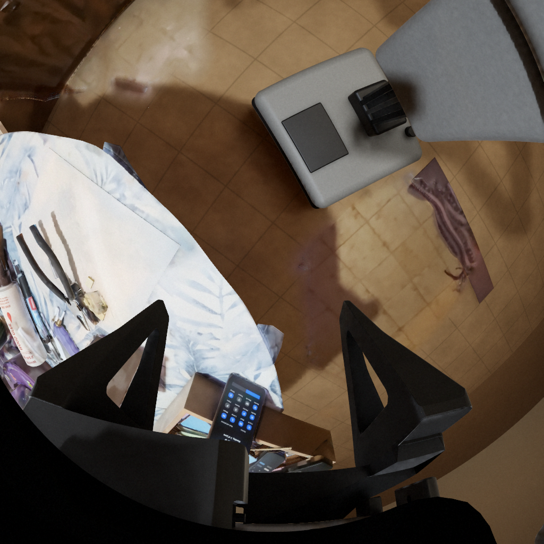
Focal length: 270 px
Prompt: Less than 20 centimeters from the camera: is that where the marker pen at 33,308 is?
Response: No.

Prompt: Say whether the white glue bottle at 19,328 sits closer to the lens than the spot at 414,377 does.
Response: No.

Prompt: How much extra distance from the camera does the spot at 120,142 have compared with the black smartphone at 234,426?
Response: It's 57.4 centimeters deeper.

Prompt: Check whether the spot at 429,347 lies at a greater depth than the dark grey pliers at 23,245.
Response: Yes.

Prompt: distance camera the spot at 70,340
Response: Maybe 42.7 centimeters.

Prompt: Let me know the depth of the spot at 244,261.
Response: Its depth is about 118.7 centimeters.

